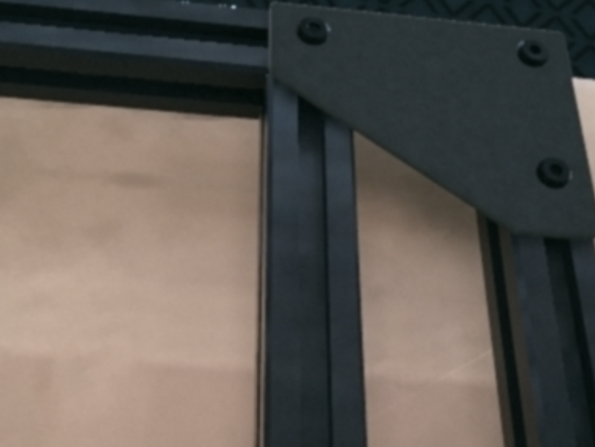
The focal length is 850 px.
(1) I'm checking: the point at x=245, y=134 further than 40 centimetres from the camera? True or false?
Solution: false
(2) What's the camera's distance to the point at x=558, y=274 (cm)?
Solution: approximately 19.0 centimetres
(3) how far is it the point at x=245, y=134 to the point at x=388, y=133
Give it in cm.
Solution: approximately 4.0 centimetres
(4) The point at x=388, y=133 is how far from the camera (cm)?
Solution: approximately 19.3 centimetres
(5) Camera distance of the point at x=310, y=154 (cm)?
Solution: approximately 19.6 centimetres
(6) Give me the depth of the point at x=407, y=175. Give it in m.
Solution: approximately 0.217 metres
